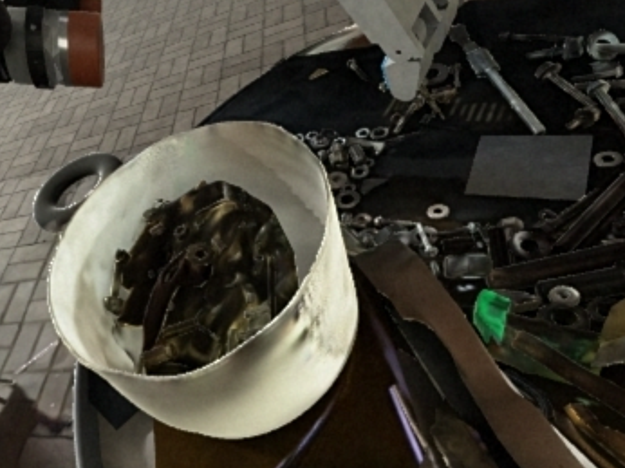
Q: From the camera's point of view, is the black sheet located at <447, 141> or the white bucket located at <282, 373> farther away?
A: black sheet
Q: i need the depth for the point at <172, 206>
I need it in millimeters. Just the number.
A: 268
Q: Determine the distance from the point at <172, 206> to the black sheet located at <447, 141>. I need it in millimeters. Just the number.
A: 209
Q: What distance separates the point at <145, 217> from the white bucket located at <282, 373> (millimeters)? Just the number.
A: 136
Q: Please report the distance between the lens and the point at <145, 217>. I need it in millimeters. Just the number.
A: 262
